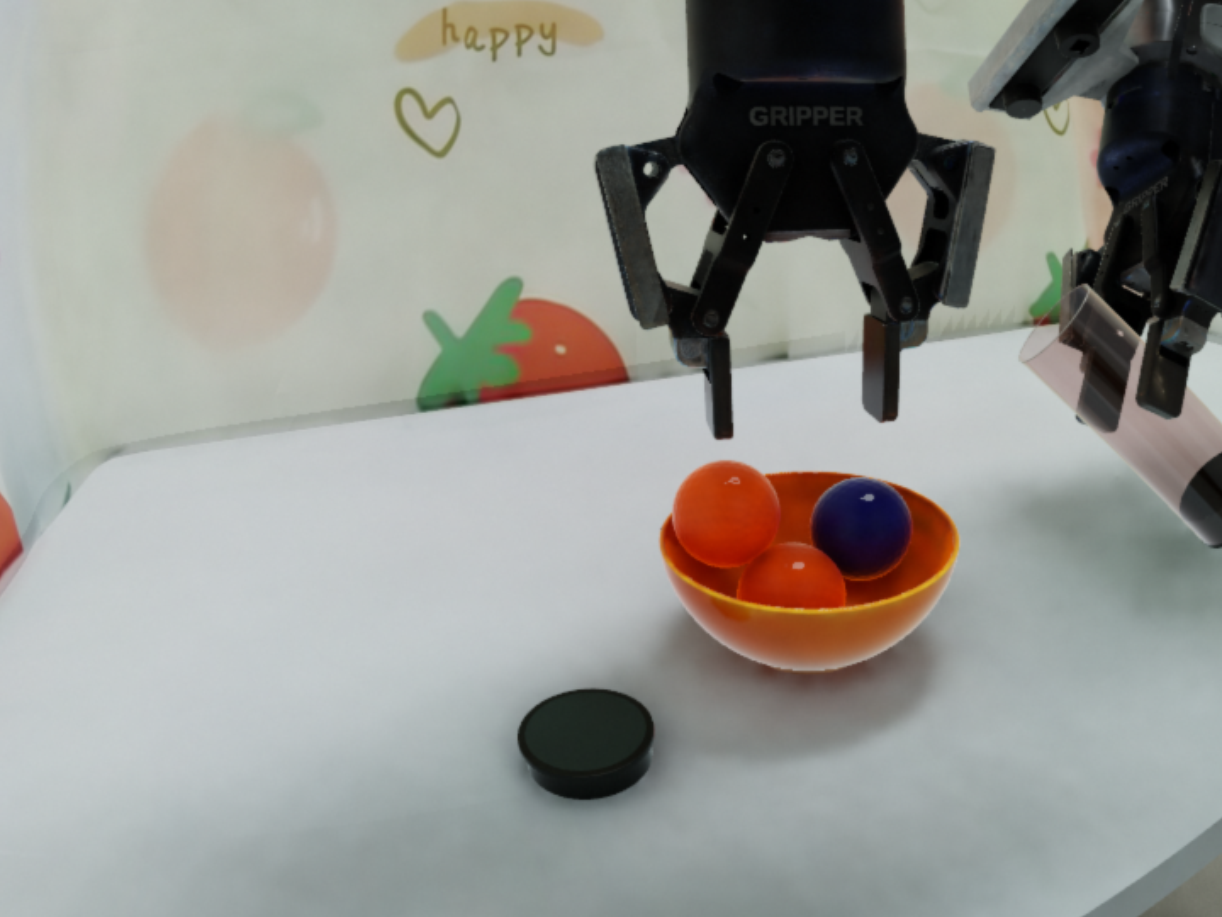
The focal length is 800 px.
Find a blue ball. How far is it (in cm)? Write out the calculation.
Location: (842, 525)
Opposite edges: (826, 490), (899, 563)
Apparent span = sqrt((899 - 826)**2 + (563 - 490)**2) = 103 px
True span ~ 4.2 cm
Depth = focal length * true span / apparent span = 800 * 4.2 / 103 = 32.6 cm
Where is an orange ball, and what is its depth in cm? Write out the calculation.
Location: (737, 520)
Opposite edges: (672, 513), (780, 513)
Apparent span = 780 - 672 = 108 px
True span ~ 4.2 cm
Depth = focal length * true span / apparent span = 800 * 4.2 / 108 = 31.1 cm
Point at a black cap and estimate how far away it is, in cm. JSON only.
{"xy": [599, 758], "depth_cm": 23.5}
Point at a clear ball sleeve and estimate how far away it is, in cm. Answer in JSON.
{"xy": [1210, 469], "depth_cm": 30.0}
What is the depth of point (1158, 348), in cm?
29.9
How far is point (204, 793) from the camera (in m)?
0.214
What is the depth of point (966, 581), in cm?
35.3
